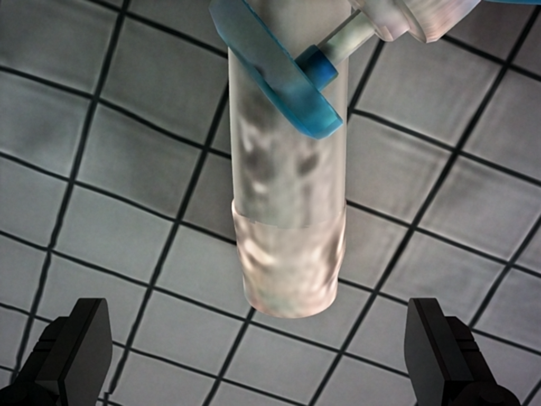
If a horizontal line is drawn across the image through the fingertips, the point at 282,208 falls above it.
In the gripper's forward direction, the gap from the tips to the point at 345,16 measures 5 centimeters.
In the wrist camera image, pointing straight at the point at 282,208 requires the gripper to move up.
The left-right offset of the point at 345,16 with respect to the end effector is 3 centimeters to the right.
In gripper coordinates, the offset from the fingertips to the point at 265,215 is 0 centimeters to the right, 1 centimeter up and 5 centimeters forward.
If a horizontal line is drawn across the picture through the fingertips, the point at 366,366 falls below it.
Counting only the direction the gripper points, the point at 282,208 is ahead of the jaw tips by 4 centimeters.
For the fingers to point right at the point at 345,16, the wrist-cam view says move up.
